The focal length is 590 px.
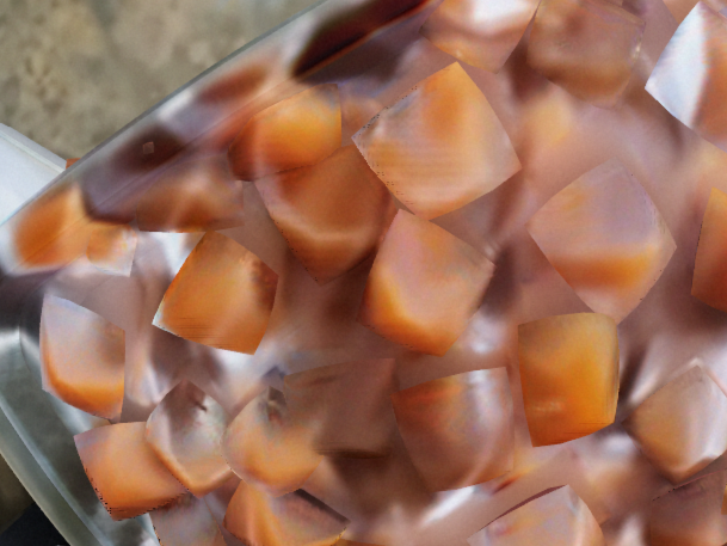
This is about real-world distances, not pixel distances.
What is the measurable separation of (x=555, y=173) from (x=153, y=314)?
0.321ft

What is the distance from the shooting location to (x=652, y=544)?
0.118m

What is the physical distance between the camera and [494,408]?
4.28 inches

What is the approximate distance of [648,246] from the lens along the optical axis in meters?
0.096

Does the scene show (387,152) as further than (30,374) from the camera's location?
No

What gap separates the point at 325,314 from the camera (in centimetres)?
12.7

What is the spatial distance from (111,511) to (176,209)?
0.074 meters

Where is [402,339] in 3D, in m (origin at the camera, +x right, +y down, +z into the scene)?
(0.008, 0.013, 0.116)

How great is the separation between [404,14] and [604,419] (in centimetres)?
8.8

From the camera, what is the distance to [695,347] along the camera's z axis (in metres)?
0.113

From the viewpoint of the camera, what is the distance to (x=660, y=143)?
115 millimetres

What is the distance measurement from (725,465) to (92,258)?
0.156m

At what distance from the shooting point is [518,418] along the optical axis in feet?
0.384

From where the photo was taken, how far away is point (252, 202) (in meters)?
0.134

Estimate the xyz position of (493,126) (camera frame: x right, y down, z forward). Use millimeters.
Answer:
(25, -28, 111)
